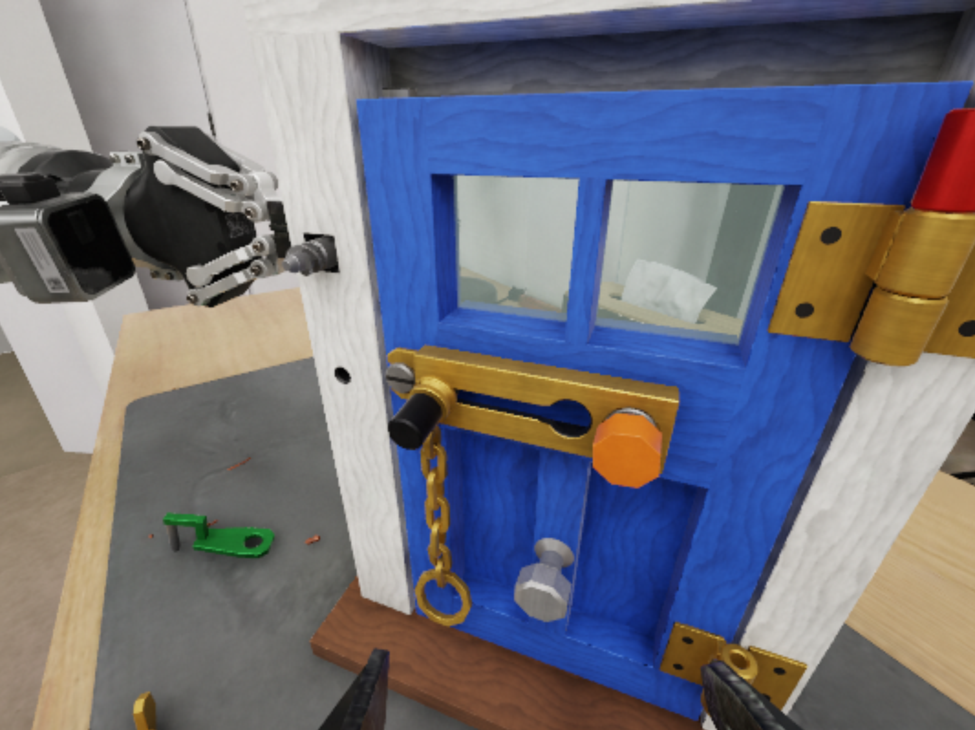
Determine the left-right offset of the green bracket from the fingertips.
Compared with the fingertips, the green bracket sits off to the side by 20.8 cm left.

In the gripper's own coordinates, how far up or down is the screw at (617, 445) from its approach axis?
Relative to where the jaws point in the wrist view, the screw at (617, 445) is 2.4 cm up.

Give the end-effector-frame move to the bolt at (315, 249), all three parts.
The hand-frame displacement from the fingertips to the bolt at (315, 249) is 7.6 cm left, 8.7 cm up and 9.9 cm forward.

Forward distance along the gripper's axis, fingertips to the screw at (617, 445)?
The along-axis distance from the fingertips to the screw at (617, 445) works out to 5.5 cm.

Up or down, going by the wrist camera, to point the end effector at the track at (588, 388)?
For the fingers to point right at the track, the wrist-cam view says move up.

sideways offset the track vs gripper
With respect to the gripper tips, the lateral displacement of the track is 2.4 cm right.

